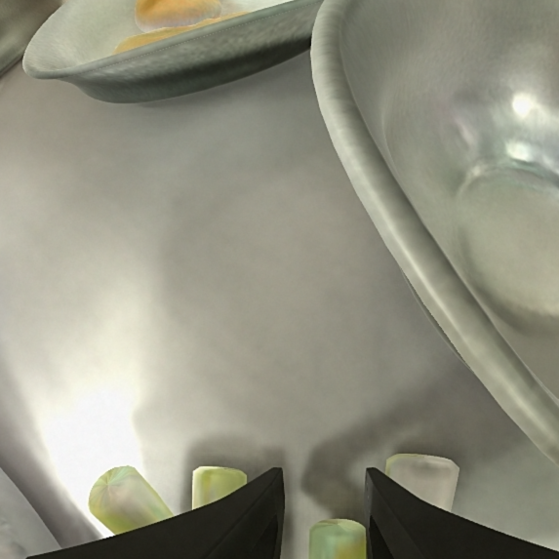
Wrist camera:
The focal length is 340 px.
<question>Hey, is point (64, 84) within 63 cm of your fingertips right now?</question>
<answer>yes</answer>
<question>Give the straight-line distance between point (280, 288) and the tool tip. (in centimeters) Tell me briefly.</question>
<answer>Point (280, 288) is located 6.6 cm from the end effector's fingertips.</answer>
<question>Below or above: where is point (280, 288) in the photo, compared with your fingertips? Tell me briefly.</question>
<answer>Point (280, 288) appears above the fingertips in the photo.</answer>
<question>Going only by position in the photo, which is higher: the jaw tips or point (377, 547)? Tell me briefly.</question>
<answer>In the photo, the jaw tips appear higher than point (377, 547).</answer>
